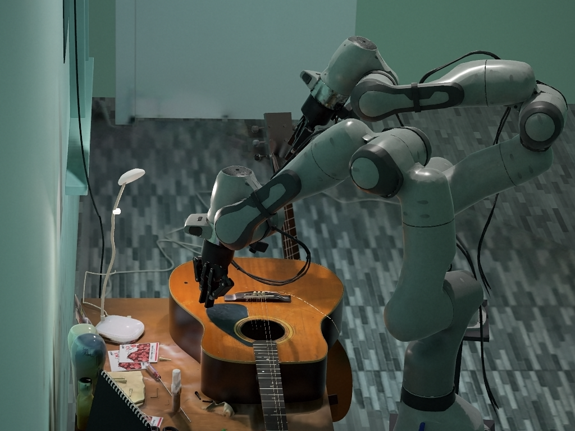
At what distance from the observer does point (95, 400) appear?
13.348ft

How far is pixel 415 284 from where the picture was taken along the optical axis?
3.956 m

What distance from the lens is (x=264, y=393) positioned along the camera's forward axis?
4.129 m

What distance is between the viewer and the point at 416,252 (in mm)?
3953

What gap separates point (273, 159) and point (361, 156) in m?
1.135

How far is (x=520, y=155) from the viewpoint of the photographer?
14.567 feet

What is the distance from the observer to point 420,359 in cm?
405.0

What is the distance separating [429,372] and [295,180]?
49.9 centimetres

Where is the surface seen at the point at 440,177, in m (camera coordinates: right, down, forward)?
(0.316, -0.078, 3.928)

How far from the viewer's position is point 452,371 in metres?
4.079

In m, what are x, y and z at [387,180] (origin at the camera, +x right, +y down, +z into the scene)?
(0.206, -0.071, 3.898)

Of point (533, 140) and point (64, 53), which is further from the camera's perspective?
point (64, 53)

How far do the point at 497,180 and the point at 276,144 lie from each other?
0.775 meters

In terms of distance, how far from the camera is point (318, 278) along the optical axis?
15.204 ft

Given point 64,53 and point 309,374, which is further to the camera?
point 64,53

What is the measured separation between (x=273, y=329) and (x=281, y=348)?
0.982ft

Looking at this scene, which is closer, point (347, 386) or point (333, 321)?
point (333, 321)
